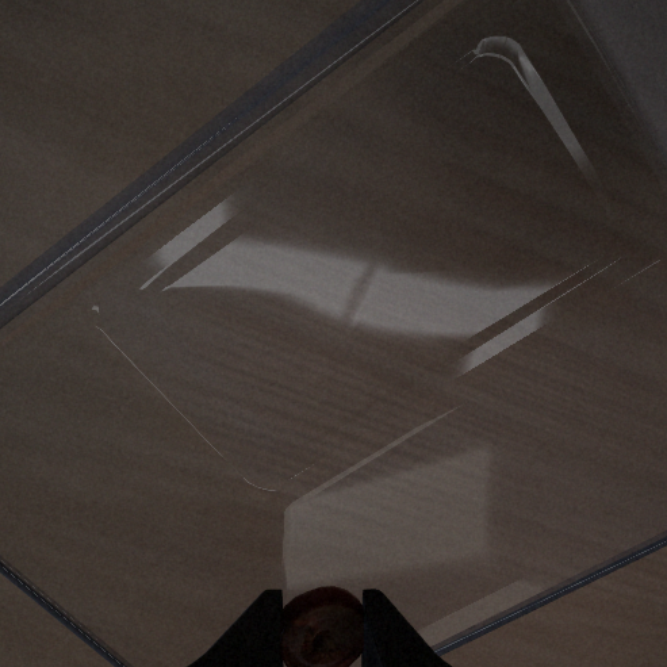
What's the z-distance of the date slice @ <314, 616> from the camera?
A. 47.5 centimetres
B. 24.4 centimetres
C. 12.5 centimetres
C
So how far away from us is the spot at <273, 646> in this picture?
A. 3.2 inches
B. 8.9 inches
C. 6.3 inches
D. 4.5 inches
D
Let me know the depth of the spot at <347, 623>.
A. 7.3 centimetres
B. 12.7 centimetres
B
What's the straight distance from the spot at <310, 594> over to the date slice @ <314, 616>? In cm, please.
0.3 centimetres
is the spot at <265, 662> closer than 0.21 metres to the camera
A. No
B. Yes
B
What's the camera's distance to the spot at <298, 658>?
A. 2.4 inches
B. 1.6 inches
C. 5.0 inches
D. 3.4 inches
C
